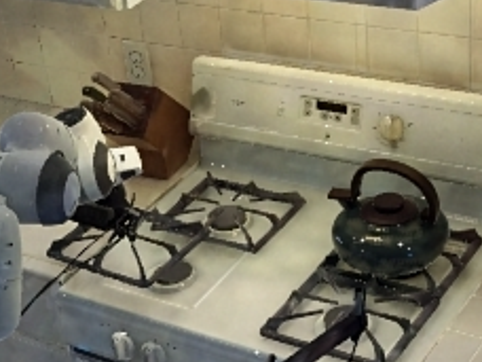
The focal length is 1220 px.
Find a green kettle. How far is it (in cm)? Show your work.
Pixel: (398, 252)
Edge pixels: (384, 159), (394, 275)
Size in the image = sqrt((394 - 384)^2 + (275 - 159)^2) = 116 px
True size ≈ 21.6 cm
Distance = focal length * true size / size in the image = 1220 * 21.6 / 116 = 227.2 cm
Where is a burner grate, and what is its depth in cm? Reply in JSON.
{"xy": [155, 216], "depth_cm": 255.2}
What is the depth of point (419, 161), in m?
2.415
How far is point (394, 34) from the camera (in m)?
2.459
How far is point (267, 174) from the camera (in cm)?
272.8
